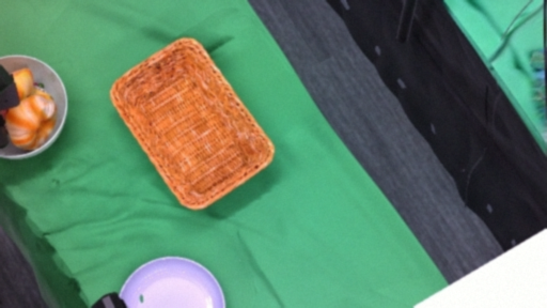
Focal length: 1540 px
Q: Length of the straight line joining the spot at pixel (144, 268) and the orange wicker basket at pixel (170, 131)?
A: About 0.9 feet
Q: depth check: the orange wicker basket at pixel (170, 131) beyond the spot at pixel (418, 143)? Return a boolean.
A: False
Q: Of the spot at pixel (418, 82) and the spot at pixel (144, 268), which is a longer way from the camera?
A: The spot at pixel (418, 82)
